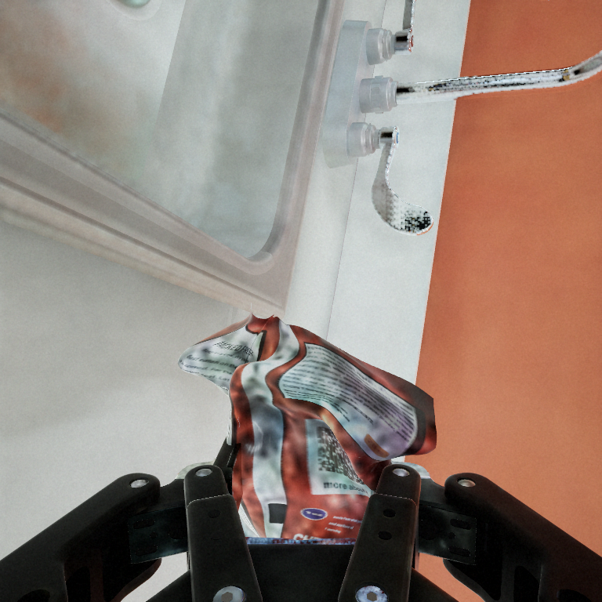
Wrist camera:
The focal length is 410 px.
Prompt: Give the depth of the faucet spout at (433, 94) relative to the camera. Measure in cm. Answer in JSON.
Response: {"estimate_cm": 38}

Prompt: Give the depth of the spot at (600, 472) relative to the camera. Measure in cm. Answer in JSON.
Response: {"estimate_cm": 37}

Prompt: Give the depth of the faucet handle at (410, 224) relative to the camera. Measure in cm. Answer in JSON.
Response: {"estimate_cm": 35}

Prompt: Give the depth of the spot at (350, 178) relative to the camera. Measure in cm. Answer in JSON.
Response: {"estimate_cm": 49}

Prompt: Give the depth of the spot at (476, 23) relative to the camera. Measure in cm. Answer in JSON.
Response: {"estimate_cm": 50}

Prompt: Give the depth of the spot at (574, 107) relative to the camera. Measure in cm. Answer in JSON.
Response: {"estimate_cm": 44}

